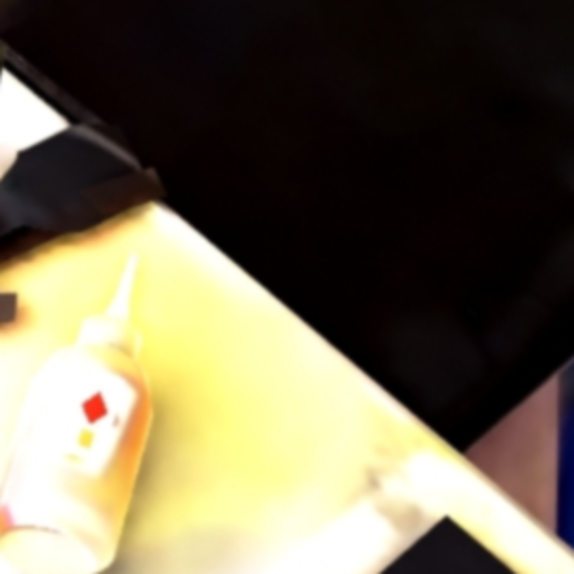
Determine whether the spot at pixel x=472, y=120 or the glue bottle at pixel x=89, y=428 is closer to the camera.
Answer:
The glue bottle at pixel x=89, y=428 is the nearer one.
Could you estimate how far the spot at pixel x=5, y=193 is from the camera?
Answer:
Its depth is about 1.16 metres.
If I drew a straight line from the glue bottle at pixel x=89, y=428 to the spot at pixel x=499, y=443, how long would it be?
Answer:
It comes to 0.57 metres.
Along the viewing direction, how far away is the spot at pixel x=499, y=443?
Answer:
About 1.52 metres.
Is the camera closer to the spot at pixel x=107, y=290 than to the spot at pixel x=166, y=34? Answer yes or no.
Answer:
yes
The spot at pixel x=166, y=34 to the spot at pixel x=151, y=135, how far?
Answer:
~0.10 metres
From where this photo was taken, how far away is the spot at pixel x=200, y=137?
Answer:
1.58 metres or so.
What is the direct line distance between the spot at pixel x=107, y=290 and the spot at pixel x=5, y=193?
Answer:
Somewhere around 0.08 metres.
